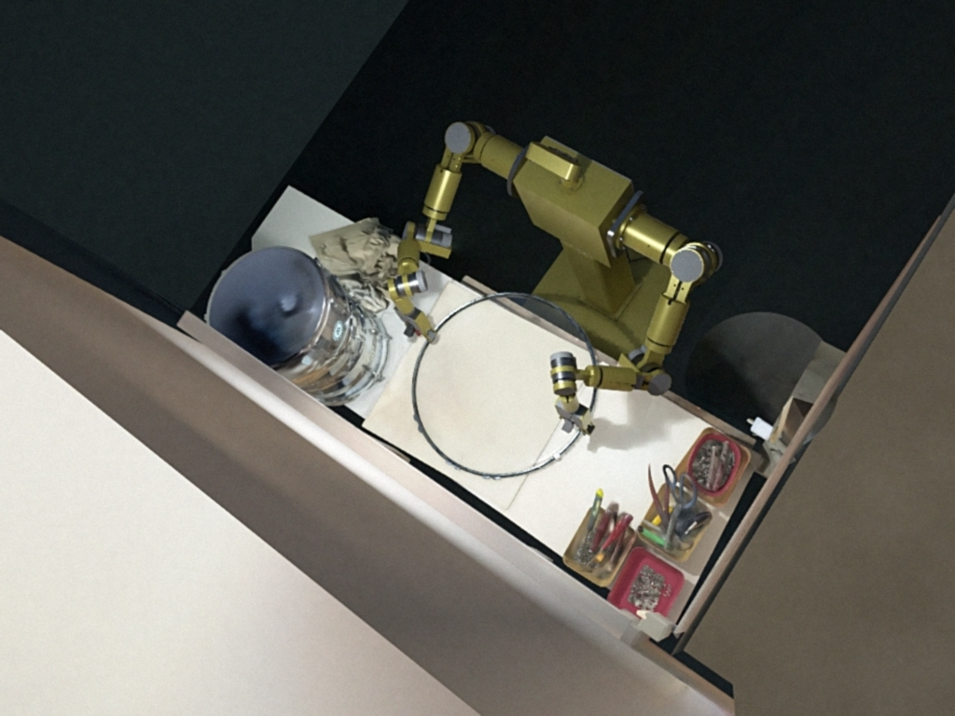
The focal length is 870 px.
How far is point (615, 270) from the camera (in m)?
2.929
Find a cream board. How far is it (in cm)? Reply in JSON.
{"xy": [396, 419], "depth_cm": 281.0}
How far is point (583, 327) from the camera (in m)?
3.225
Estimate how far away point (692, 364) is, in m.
2.809
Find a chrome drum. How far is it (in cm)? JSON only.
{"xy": [370, 359], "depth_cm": 279.0}
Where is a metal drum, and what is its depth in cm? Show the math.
Location: (266, 300)
Edges: (228, 267), (342, 346)
Size in the image = √((342 - 228)² + (346 - 267)²) = 139 px
True size ≈ 41.3 cm
Depth = focal length · true size / size in the image = 870 · 41.3 / 139 = 258.5 cm
